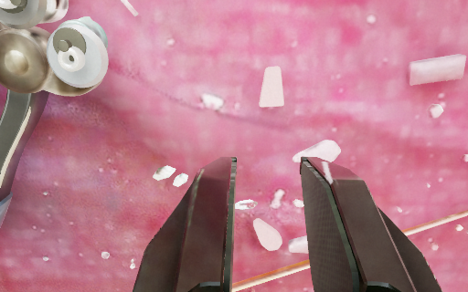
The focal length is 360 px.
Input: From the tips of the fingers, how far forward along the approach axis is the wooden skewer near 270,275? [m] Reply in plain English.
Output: The axial distance from the jaws to the wooden skewer near 270,275 is 0.027 metres.
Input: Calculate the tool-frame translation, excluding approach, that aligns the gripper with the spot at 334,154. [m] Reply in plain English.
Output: In gripper coordinates, pointing the fingers straight at the spot at 334,154 calls for a shift of 0.029 metres to the right and 0.018 metres down.
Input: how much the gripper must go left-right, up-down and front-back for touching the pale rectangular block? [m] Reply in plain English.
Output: For the tool tip to get to the pale rectangular block, move it 0.058 metres to the right, 0.016 metres up and 0.041 metres forward.
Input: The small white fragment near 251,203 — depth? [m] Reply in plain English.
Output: Measured from the camera, the small white fragment near 251,203 is 0.156 metres away.
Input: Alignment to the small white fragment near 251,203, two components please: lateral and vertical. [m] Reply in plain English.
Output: Pointing the fingers straight at the small white fragment near 251,203 calls for a shift of 0.004 metres to the left and 0.042 metres down.
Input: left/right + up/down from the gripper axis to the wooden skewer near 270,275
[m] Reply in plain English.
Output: In gripper coordinates, pointing the fingers straight at the wooden skewer near 270,275 calls for a shift of 0.005 metres to the right and 0.080 metres down.
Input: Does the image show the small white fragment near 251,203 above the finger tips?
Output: No.
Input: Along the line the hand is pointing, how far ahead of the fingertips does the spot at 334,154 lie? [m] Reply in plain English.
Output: Along the tool axis, the spot at 334,154 sits beyond the tool tip by 0.036 metres.
